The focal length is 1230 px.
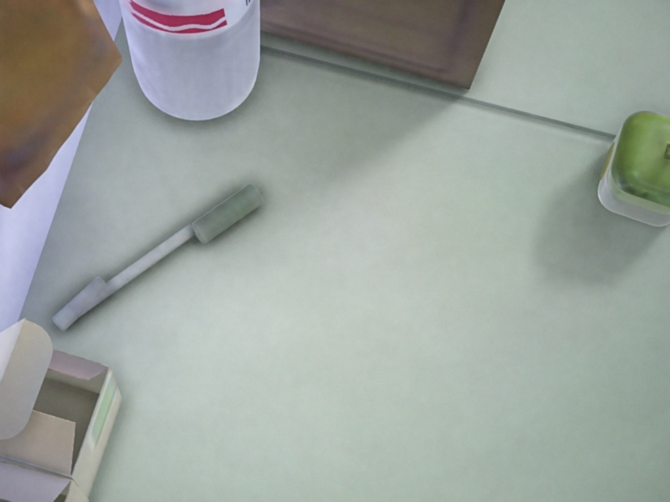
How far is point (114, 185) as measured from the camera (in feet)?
2.04

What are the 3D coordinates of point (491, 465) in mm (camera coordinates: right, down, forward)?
(75, 103, 592)

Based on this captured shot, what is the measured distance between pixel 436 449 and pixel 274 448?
78mm

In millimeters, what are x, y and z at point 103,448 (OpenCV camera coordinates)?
(-108, 92, 574)

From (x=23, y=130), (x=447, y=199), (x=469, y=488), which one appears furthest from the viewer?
(x=447, y=199)

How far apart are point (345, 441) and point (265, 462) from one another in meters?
0.04

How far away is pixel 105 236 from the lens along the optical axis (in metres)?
0.61

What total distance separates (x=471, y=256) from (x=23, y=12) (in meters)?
0.26

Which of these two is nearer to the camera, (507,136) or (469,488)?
(469,488)

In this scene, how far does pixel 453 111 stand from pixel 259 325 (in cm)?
15.6

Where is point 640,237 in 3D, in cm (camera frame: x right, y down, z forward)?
(15.8, -0.7, 63.7)

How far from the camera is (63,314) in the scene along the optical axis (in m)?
0.59

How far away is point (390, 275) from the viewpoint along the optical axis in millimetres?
619

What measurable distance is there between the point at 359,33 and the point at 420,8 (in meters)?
0.05

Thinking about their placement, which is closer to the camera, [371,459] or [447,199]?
[371,459]

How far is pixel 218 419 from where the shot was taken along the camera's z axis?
1.929 feet

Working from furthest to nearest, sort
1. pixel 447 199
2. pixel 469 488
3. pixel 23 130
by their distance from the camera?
pixel 447 199
pixel 469 488
pixel 23 130

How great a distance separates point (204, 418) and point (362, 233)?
0.403 feet

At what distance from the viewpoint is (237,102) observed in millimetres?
623

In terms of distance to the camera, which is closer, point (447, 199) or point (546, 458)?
point (546, 458)

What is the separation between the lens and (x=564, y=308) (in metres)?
0.62

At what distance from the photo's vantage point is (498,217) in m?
0.63

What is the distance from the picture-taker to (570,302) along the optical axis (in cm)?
62.2
